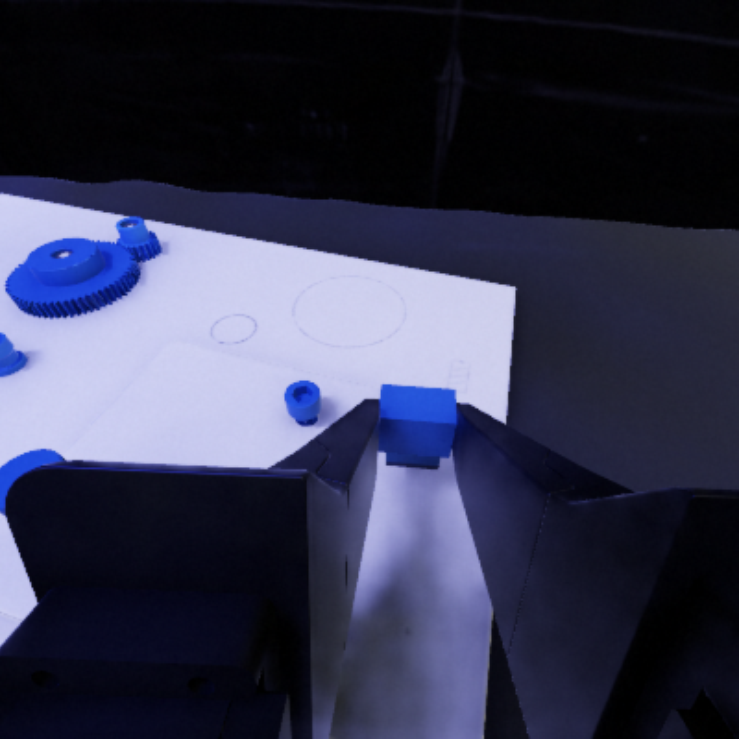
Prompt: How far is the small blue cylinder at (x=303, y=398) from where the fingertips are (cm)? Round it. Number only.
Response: 5

